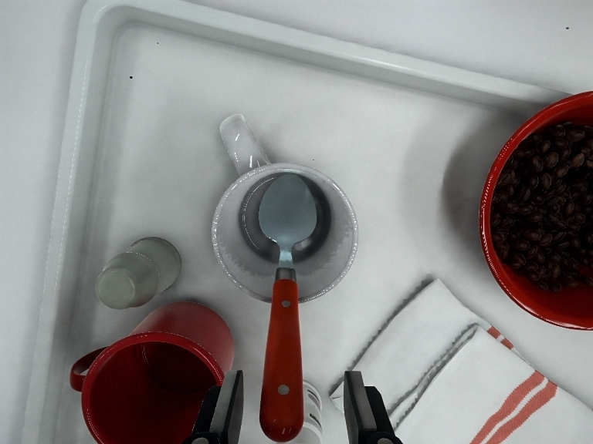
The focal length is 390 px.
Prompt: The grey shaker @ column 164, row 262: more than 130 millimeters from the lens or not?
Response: Yes.

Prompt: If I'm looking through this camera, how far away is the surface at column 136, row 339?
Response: About 233 millimeters.

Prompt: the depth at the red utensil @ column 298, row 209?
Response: Roughly 287 millimeters from the viewpoint.

